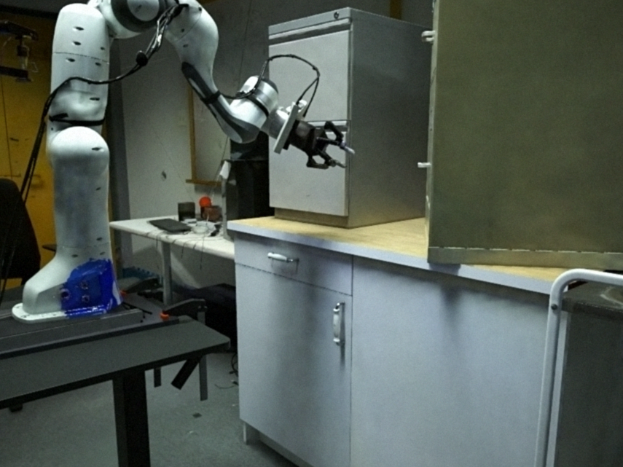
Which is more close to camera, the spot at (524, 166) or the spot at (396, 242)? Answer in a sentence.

Checking the spot at (524, 166) against the spot at (396, 242), the one with less depth is the spot at (524, 166).

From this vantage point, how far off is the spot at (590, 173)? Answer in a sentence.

The spot at (590, 173) sits 1.18 m from the camera.

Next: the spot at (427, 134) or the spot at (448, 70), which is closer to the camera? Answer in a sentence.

Between the spot at (427, 134) and the spot at (448, 70), the one more in the foreground is the spot at (448, 70).

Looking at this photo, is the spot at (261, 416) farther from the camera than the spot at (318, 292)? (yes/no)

Yes.

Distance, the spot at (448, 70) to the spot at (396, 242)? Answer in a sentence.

The spot at (396, 242) lies at a distance from the spot at (448, 70) of about 0.52 m.

